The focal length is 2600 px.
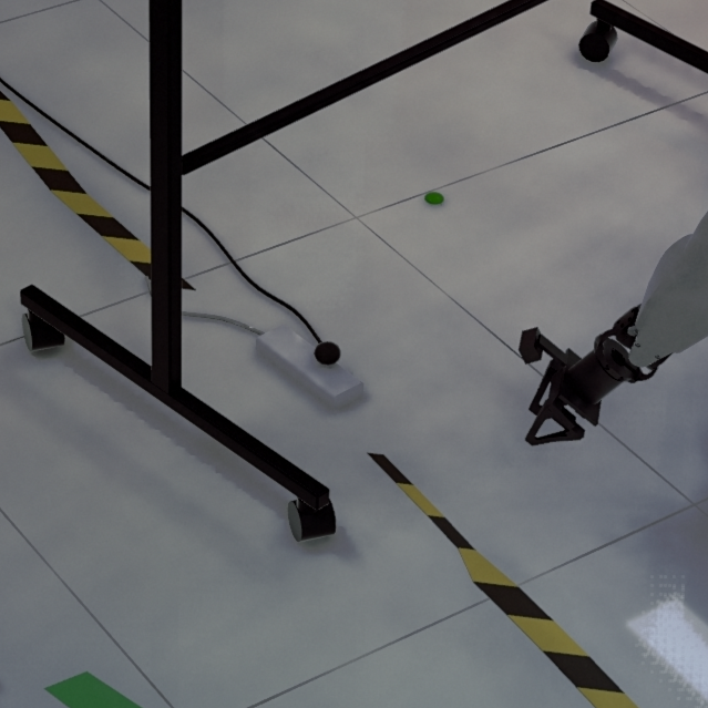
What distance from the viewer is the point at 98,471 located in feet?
11.56

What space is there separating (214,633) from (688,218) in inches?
47.24

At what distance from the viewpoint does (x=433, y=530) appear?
346.2cm

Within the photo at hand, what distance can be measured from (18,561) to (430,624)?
54.2 cm

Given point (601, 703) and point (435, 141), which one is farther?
point (435, 141)

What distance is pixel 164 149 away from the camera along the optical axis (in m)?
3.28

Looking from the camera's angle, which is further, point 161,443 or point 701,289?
point 161,443

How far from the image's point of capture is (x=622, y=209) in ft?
13.41

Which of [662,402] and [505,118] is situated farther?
[505,118]

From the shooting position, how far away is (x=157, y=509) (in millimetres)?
3468

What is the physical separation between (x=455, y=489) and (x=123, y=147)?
959 millimetres

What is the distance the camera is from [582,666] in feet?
10.72

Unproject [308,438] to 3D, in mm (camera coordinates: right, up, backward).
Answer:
(-63, -117, -3602)

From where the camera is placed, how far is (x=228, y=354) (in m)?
3.75

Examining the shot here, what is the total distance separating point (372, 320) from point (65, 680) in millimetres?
858

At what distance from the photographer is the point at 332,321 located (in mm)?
3819

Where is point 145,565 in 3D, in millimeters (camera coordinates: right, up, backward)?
(-271, -275, -3379)
